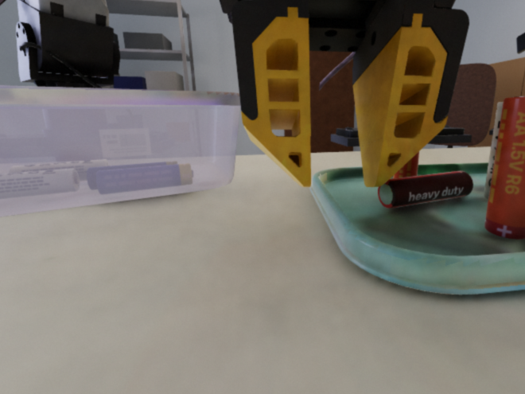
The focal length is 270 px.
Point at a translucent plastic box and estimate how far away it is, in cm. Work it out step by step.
Location: (92, 154)
Edge pixels: (68, 87), (68, 208)
Apparent span = 208 - 87 = 121 px
True span ≈ 5.8 cm
Depth = focal length · true span / apparent span = 270 · 5.8 / 121 = 12.9 cm
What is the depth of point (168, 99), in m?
0.132
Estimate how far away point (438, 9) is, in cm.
9.4
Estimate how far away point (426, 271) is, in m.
0.070
